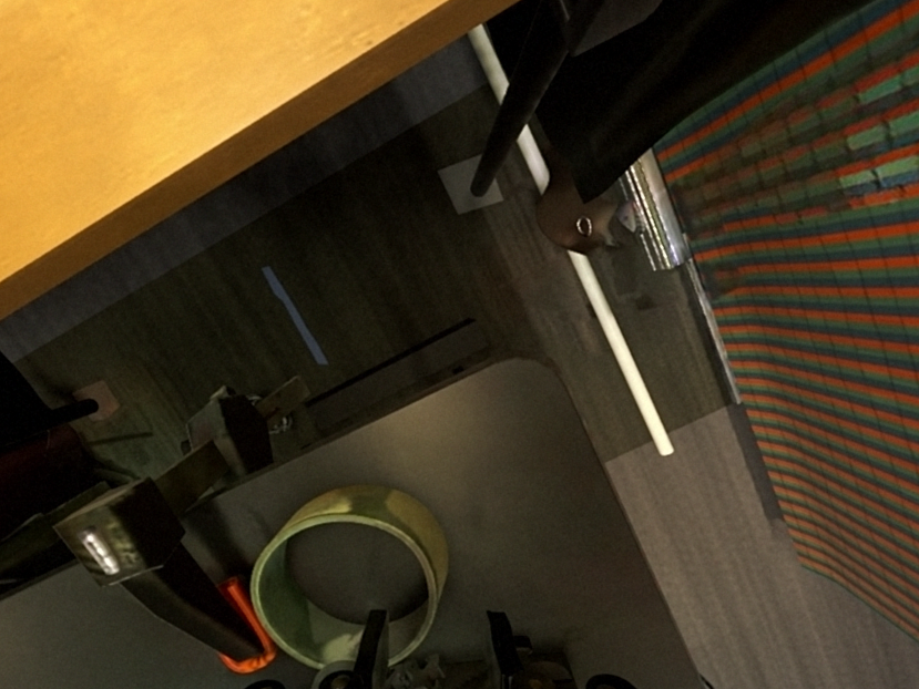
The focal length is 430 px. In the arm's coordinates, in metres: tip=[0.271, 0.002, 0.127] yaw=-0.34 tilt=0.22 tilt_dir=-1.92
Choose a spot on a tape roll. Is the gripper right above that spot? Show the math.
Tape roll: at (307, 637)
Going straight down, the gripper lands at: (436, 579)
Error right in the image ≈ -0.061 m
Error up in the image ≈ -0.035 m
Image right, in the arm's axes = (cos(yaw), sin(yaw)) = (cos(-0.34), sin(-0.34)) = (0.943, -0.333)
Image up, in the arm's axes = (-sin(yaw), cos(yaw)) = (0.333, 0.943)
Move = error right × image right + error up × image up = -0.061 × (0.943, -0.333) + (-0.035) × (0.333, 0.943) = (-0.069, -0.013) m
New position = tip + move = (0.271, 0.002) + (-0.069, -0.013) = (0.202, -0.011) m
Distance to move = √((-0.069)² + (-0.013)²) = 0.070 m
Lined up (within 0.02 m)? 0.070 ≥ 0.02, so no
